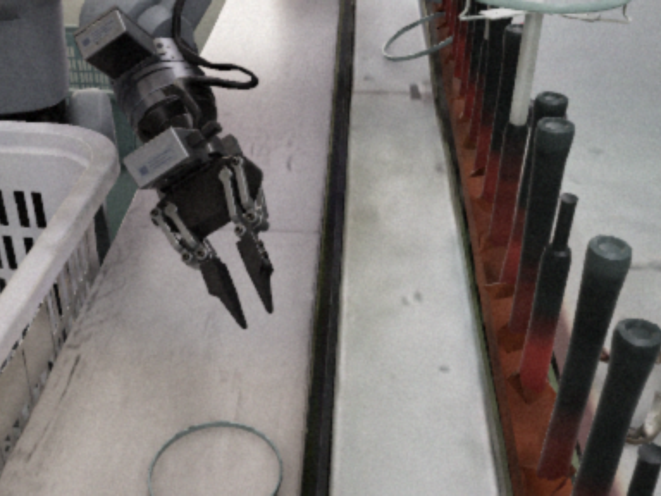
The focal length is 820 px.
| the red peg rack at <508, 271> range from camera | 529 mm. |
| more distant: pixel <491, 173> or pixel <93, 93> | Pixel <93, 93>. |
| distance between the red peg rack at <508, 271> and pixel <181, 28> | 359 mm. |
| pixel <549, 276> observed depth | 416 mm. |
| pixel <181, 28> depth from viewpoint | 700 mm. |
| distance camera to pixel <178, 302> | 870 mm. |
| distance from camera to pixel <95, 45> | 617 mm. |
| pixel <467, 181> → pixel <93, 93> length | 651 mm. |
